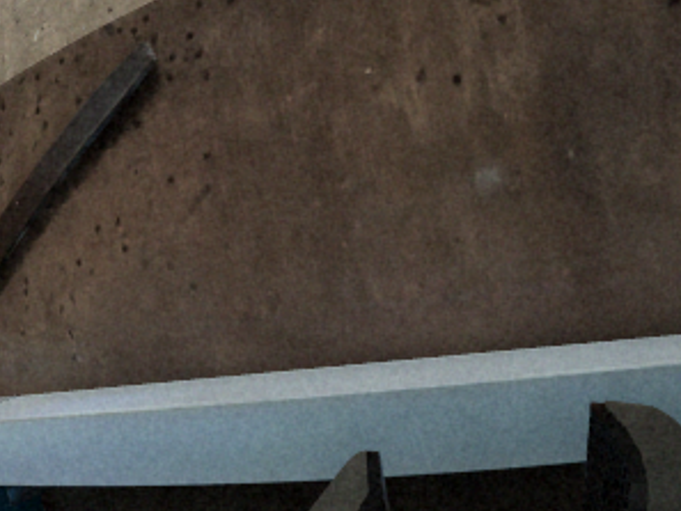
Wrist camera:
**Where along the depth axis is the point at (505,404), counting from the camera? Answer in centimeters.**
16cm

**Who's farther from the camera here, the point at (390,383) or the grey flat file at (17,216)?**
The grey flat file at (17,216)

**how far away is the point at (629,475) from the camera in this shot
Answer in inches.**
3in

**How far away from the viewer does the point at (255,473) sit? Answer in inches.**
7in

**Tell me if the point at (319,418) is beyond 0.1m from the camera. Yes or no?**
Yes

